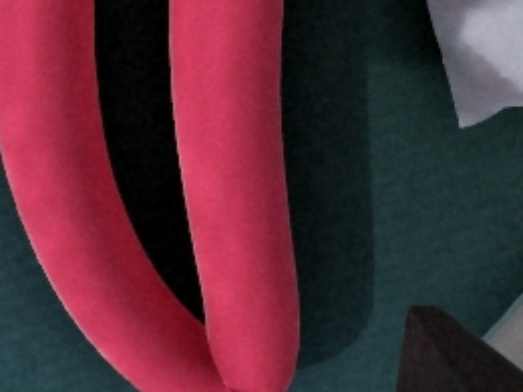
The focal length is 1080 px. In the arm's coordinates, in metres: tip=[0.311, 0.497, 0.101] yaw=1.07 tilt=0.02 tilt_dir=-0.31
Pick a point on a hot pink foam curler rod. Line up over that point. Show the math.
Hot pink foam curler rod: at (212, 143)
Where the gripper would land: (139, 94)
Gap right in the image ≈ 0.011 m
Gap up in the image ≈ 0.000 m
Image right, in the arm's axes = (cos(yaw), sin(yaw)) = (cos(1.07), sin(1.07)) = (0.480, 0.877)
Image up, in the arm's axes = (-sin(yaw), cos(yaw)) = (-0.877, 0.480)
Move = gap right × image right + gap up × image up = 0.011 × (0.480, 0.877) + 0.000 × (-0.877, 0.480) = (0.005, 0.010) m
Target = tip + move = (0.311, 0.497) + (0.005, 0.010) = (0.316, 0.507) m
Length of the move = √(0.005² + 0.010²) = 0.011 m
Lined up to begin with (within 0.02 m)? 0.011 < 0.02, so yes
